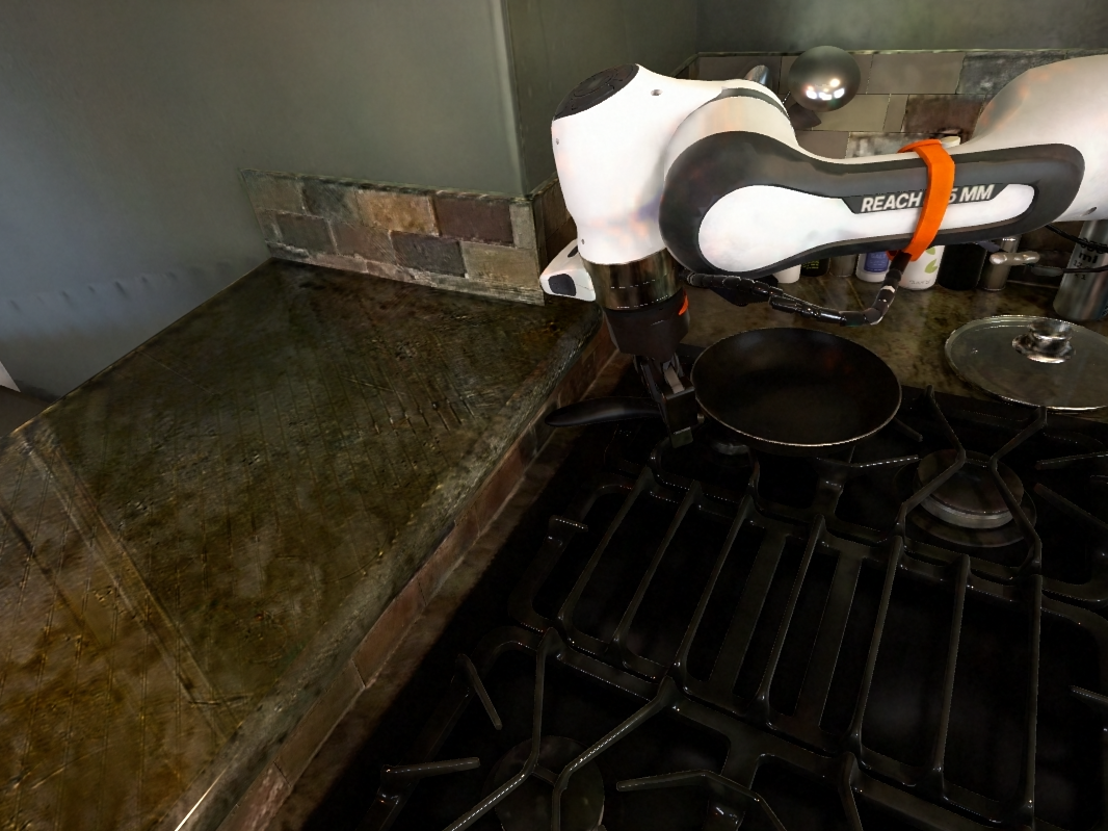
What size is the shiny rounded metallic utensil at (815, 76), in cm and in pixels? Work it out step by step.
Physical size ≈ 8.7 cm
Edges: (789, 71), (859, 86)
Size in pixels = √((859 − 789)² + (86 − 71)²) = 72 px
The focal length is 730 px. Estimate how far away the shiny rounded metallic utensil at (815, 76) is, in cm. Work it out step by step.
Distance = focal length × physical size / size in pixels = 730 × 8.7 / 72 = 88.2 cm
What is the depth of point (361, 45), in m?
0.724
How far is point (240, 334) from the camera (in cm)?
83.8
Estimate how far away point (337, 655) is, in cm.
49.7
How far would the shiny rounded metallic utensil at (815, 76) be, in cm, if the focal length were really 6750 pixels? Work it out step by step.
Distance = focal length × physical size / size in pixels = 6750 × 8.7 / 72 = 815.6 cm
